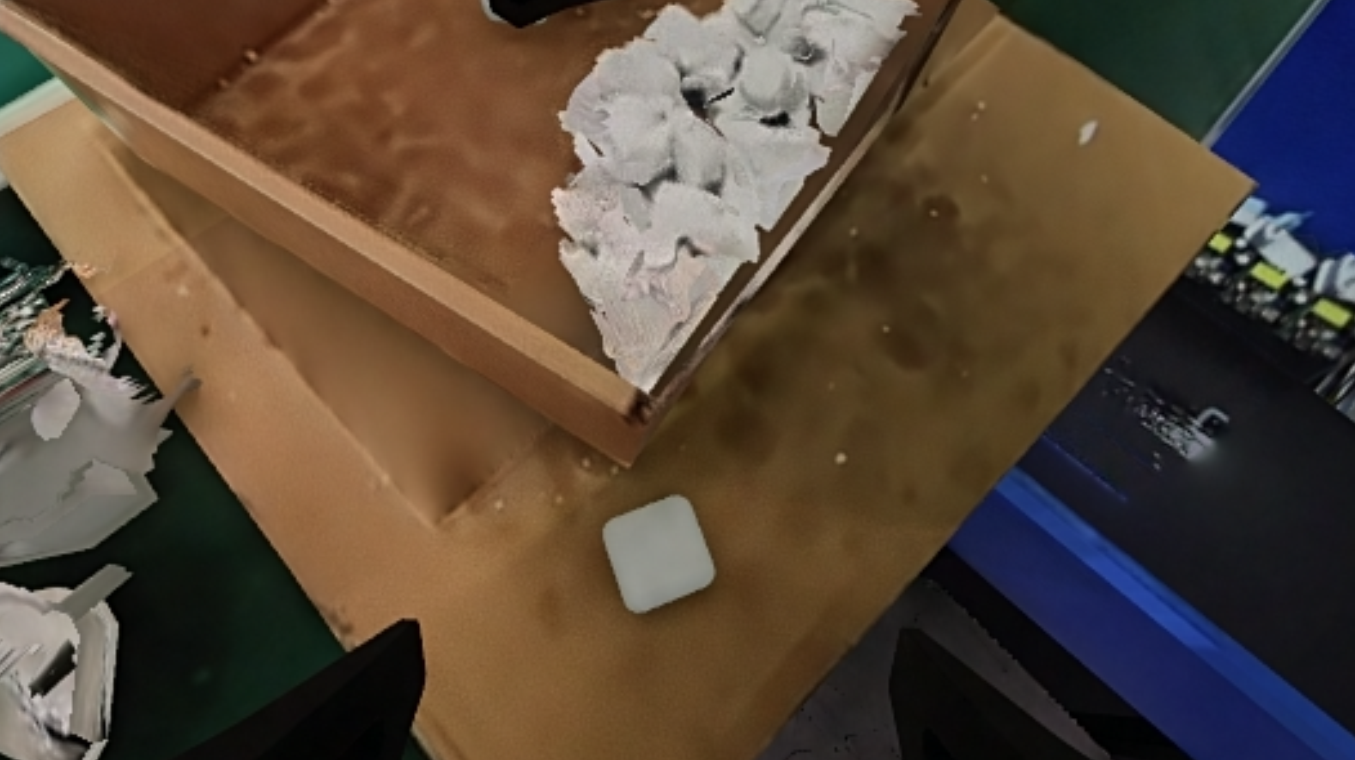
the white rounded block at (668, 542) est. width - 1.2 inches
the white rounded block at (668, 542) depth from viewpoint - 7.7 inches
